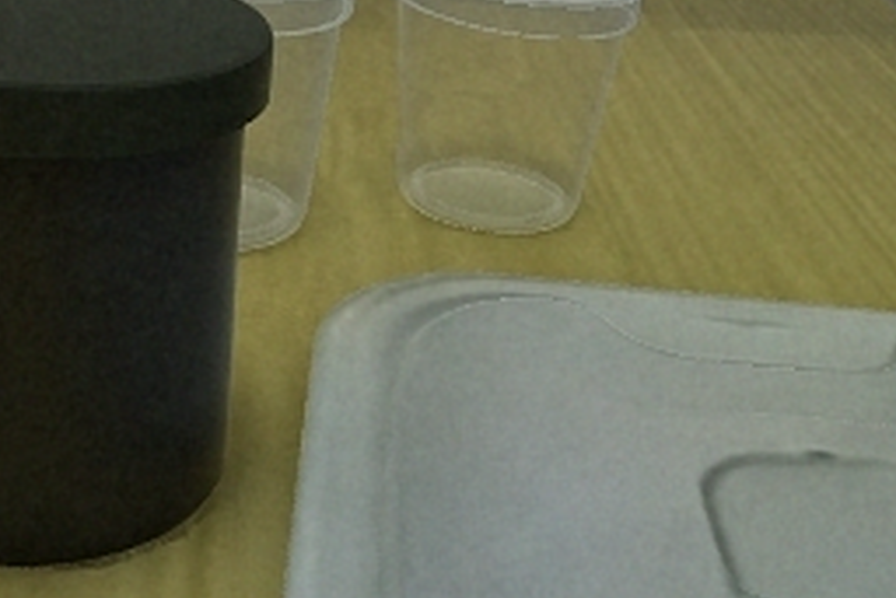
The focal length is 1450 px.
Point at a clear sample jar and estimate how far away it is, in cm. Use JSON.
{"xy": [551, 47], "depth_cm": 31.3}
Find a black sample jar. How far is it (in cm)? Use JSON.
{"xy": [92, 393], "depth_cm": 19.6}
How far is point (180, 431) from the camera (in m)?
0.21
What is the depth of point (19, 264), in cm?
18.3
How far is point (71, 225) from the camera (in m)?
0.18
